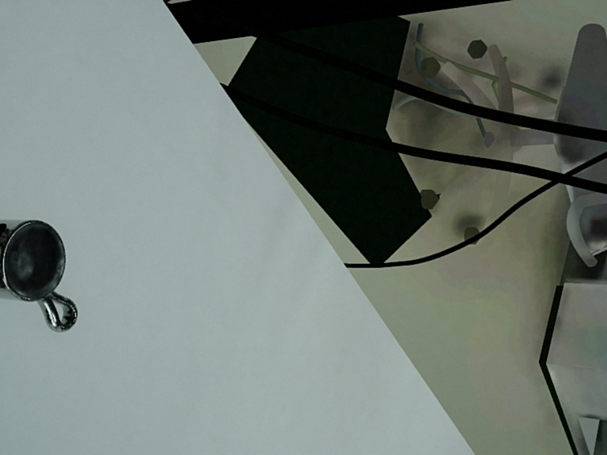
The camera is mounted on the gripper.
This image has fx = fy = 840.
The camera sees pixel (340, 323) at a depth of 14.1 inches.
Between pixel (102, 222) and pixel (296, 259), the greater distance from the camera belongs to pixel (296, 259).
From the lens, pixel (156, 223) is about 10.2 inches away.
In this image, the depth of pixel (133, 80) is roughly 9.8 inches.
In the depth comparison of pixel (266, 435) and pixel (124, 73), the closer one is pixel (124, 73).
